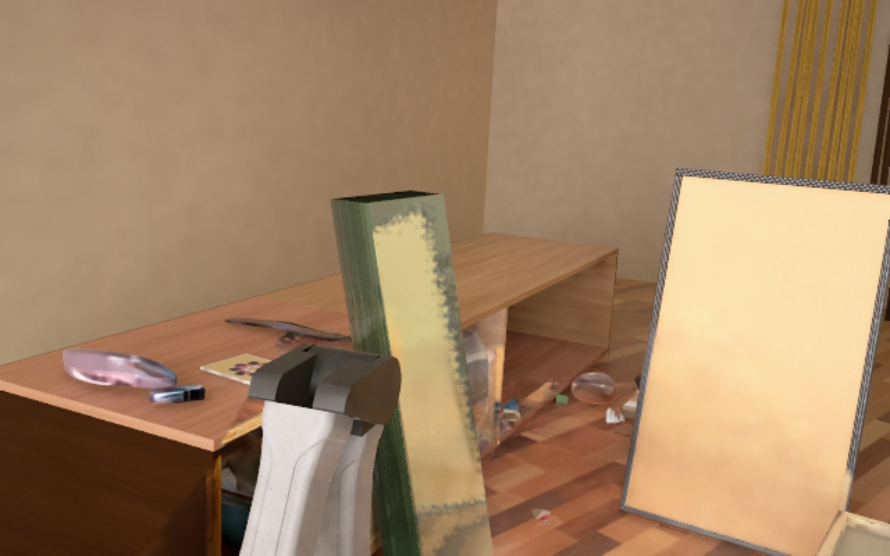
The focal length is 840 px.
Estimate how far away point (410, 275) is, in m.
1.266
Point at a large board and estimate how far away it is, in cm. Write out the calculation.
Position in the image: (758, 467)
Endpoints: (728, 544), (790, 177)
Apparent size = √((790 − 728)² + (544 − 177)²) = 372 px
Physical size ≈ 65.8 cm
Distance from the camera = focal length × physical size / apparent size = 840 × 65.8 / 372 = 148.6 cm
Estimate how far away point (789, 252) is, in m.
1.463
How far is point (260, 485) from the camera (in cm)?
68.0
